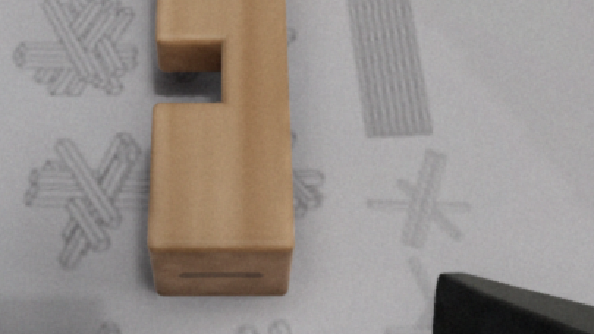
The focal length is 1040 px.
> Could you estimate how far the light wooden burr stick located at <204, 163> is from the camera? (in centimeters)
13.5 cm.
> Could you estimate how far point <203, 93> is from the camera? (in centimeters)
16.1 cm.
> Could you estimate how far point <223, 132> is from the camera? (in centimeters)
13.7 cm.
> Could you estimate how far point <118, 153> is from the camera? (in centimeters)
15.5 cm.
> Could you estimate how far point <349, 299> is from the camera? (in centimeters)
14.7 cm.
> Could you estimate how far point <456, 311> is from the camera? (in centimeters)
9.0 cm.
